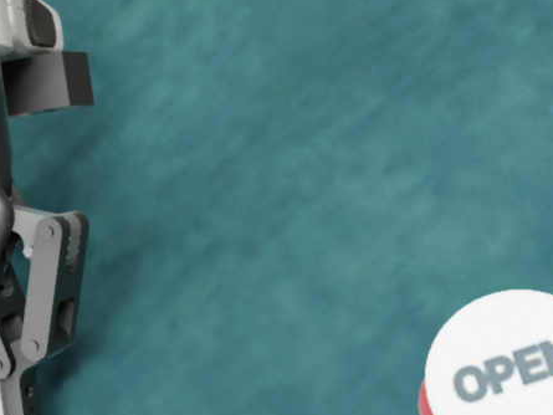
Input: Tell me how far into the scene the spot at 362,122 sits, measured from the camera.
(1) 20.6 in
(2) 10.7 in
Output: (1) 20.6 in
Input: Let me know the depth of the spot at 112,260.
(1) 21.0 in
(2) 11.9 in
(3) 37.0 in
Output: (1) 21.0 in
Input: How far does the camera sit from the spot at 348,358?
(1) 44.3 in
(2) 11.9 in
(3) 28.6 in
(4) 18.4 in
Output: (4) 18.4 in
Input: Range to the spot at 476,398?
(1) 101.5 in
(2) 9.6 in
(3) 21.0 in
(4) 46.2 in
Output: (2) 9.6 in
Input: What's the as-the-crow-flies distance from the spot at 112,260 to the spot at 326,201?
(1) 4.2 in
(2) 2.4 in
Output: (1) 4.2 in
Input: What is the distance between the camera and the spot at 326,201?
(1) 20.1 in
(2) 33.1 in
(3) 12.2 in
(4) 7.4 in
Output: (1) 20.1 in
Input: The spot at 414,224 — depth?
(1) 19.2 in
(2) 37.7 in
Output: (1) 19.2 in
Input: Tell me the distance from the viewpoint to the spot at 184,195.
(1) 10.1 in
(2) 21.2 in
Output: (2) 21.2 in
